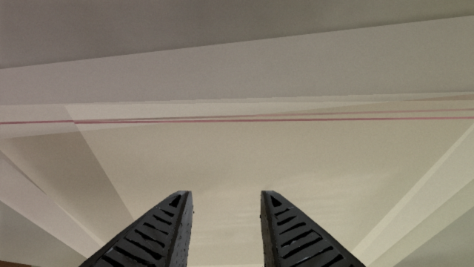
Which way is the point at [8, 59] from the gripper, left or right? left
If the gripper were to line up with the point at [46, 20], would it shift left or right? left
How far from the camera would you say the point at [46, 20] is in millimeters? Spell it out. seventy-two millimetres
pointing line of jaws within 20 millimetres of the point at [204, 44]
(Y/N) N
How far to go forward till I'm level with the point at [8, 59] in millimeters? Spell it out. ten millimetres
